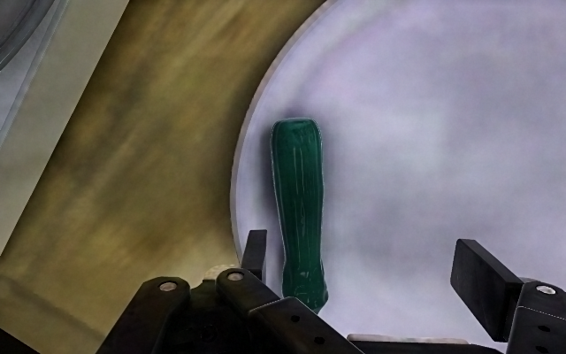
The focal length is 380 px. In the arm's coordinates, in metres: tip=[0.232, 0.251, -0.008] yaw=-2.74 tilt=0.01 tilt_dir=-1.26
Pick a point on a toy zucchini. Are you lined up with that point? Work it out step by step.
Toy zucchini: pixel (301, 227)
Spot straight below the gripper: (342, 211)
Error right in the image ≈ -0.023 m
Error up in the image ≈ -0.001 m
Image right, in the arm's axes = (cos(yaw), sin(yaw)) = (cos(-2.74), sin(-2.74)) = (-0.920, -0.391)
Image up, in the arm's axes = (-sin(yaw), cos(yaw)) = (0.391, -0.920)
Move = error right × image right + error up × image up = -0.023 × (-0.920, -0.391) + (-0.001) × (0.391, -0.920) = (0.021, 0.010) m
Goal = tip + move = (0.232, 0.251) + (0.021, 0.010) = (0.253, 0.261) m
Distance to move = √(0.021² + 0.010²) = 0.023 m
Lined up (within 0.02 m)? 0.023 ≥ 0.02, so no
